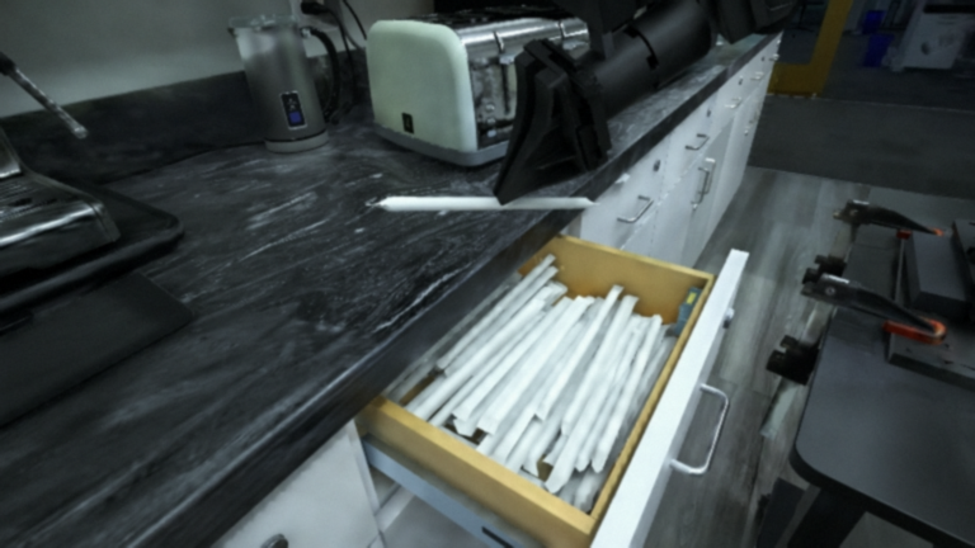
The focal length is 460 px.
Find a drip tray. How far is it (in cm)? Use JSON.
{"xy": [56, 223], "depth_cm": 39.5}
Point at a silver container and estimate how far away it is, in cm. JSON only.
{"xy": [286, 90], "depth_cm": 68.6}
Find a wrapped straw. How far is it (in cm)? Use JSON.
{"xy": [519, 204], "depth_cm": 43.4}
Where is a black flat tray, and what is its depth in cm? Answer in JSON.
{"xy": [90, 348], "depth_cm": 35.1}
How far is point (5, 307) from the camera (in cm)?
37.4
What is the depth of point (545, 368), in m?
0.487
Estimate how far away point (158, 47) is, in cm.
67.7
